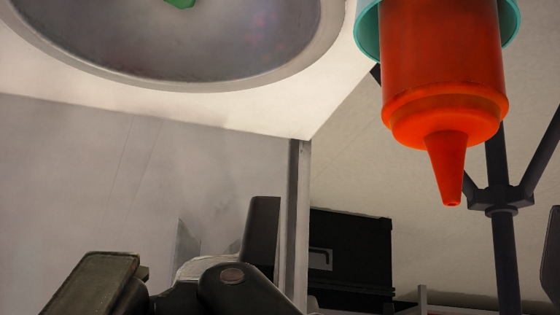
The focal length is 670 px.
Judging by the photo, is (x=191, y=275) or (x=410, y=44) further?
(x=410, y=44)

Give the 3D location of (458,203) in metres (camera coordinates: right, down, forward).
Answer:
(0.047, 0.012, 0.177)

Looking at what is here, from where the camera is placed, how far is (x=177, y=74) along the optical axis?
374 mm

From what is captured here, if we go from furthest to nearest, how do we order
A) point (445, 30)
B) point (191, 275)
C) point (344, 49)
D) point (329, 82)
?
point (329, 82) → point (344, 49) → point (445, 30) → point (191, 275)

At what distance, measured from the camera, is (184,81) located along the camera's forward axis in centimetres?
37.3

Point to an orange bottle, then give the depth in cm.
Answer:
(467, 99), 17.3 cm

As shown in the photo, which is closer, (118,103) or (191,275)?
(191,275)

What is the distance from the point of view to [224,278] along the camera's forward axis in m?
0.116

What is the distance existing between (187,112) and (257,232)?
0.931 feet

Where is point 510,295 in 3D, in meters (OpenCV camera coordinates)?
(0.229, 0.137, 0.663)

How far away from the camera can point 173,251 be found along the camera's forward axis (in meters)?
0.381

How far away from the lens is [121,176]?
40.3cm

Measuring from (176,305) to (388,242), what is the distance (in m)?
2.009

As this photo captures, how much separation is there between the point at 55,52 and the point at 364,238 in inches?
70.05

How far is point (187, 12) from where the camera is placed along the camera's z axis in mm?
375

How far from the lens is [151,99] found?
0.399 metres

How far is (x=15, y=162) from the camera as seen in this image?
388 mm

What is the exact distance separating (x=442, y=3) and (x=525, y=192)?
0.549 metres
